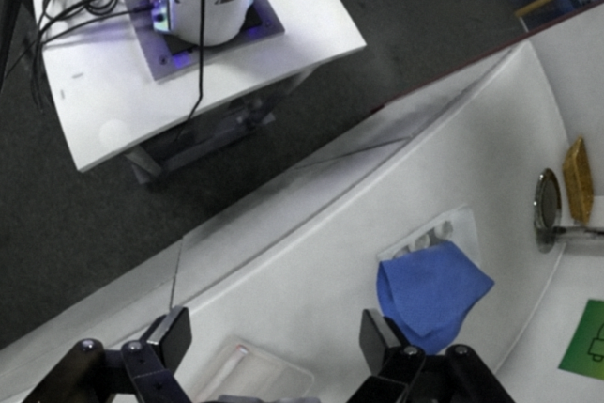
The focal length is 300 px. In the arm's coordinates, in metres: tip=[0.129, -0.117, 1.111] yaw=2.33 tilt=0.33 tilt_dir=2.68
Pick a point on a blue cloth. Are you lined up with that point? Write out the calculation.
Blue cloth: at (435, 302)
Spot straight below the gripper: (201, 212)
Offset right in the image ≈ 0.216 m
Offset up in the image ≈ -0.062 m
Image right, in the arm's axes = (cos(yaw), sin(yaw)) = (cos(2.33), sin(2.33)) = (-0.688, 0.725)
Image up, in the arm's axes = (-sin(yaw), cos(yaw)) = (-0.725, -0.688)
Move = offset right × image right + offset up × image up = 0.216 × (-0.688, 0.725) + (-0.062) × (-0.725, -0.688) = (-0.104, 0.199) m
Target = tip + move = (0.129, -0.117) + (-0.104, 0.199) = (0.025, 0.082) m
Distance to move = √((-0.104)² + 0.199²) = 0.225 m
Lined up (within 0.02 m)? 0.225 ≥ 0.02, so no
